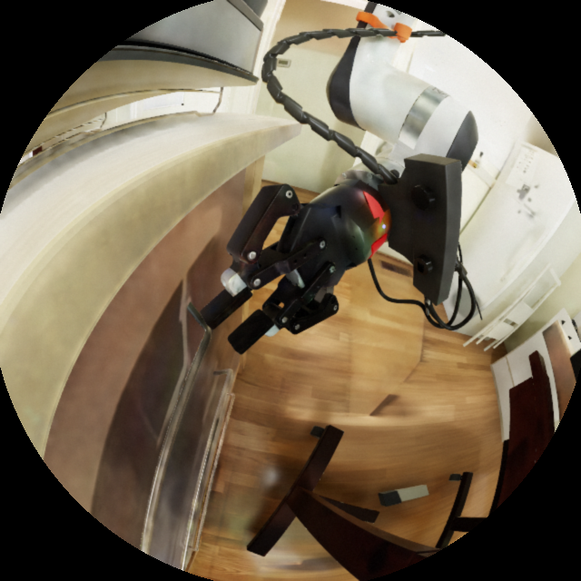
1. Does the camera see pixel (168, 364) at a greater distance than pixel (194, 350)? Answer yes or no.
no
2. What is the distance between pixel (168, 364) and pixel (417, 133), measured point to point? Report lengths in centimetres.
They're about 31.4cm apart.
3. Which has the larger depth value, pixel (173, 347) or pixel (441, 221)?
Pixel (173, 347), I'd say.
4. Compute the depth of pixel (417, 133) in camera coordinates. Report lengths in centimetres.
Roughly 12.8cm.
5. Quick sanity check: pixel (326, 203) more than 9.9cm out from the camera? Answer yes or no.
yes
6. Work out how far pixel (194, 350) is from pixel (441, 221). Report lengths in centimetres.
It's about 27.7cm.
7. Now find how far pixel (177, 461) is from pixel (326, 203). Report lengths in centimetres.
Just about 34.3cm.
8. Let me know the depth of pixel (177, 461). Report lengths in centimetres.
About 17.7cm from the camera.
